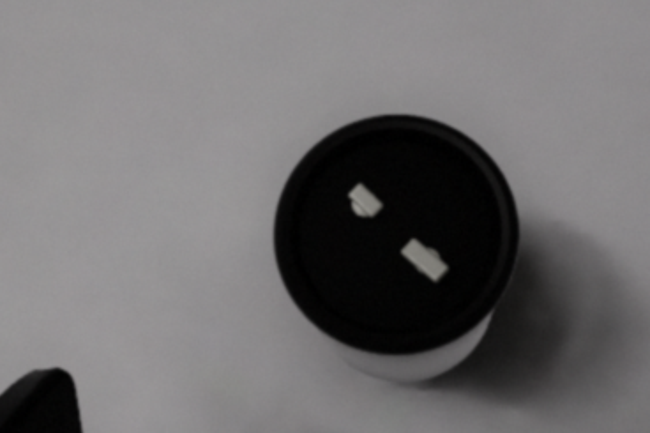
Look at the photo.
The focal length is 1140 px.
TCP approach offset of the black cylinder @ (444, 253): 18 mm
